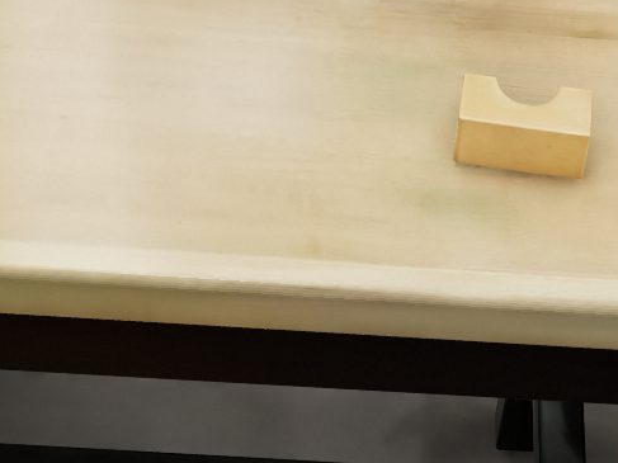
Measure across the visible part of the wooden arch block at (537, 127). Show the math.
Real size ≈ 7.6 cm
Edge pixels: (458, 117), (589, 135)
Apparent size = sqrt((589 - 458)^2 + (135 - 117)^2) = 132 px
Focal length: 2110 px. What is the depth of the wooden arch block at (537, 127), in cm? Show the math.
Distance = focal length * real size / apparent size = 2110 * 7.6 / 132 = 121.5 cm
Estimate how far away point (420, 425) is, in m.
2.245
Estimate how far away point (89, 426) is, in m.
2.205
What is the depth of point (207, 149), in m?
1.216
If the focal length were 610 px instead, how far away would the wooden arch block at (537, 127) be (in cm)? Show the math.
Distance = focal length * real size / apparent size = 610 * 7.6 / 132 = 35.1 cm
